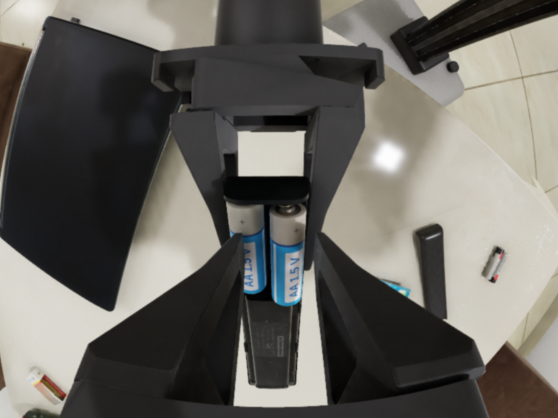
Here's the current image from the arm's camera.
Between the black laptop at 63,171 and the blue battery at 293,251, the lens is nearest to the blue battery.
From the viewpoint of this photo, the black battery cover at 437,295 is 0.362 meters away.
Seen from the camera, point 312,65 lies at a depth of 0.119 meters.
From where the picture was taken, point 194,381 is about 0.050 meters away.
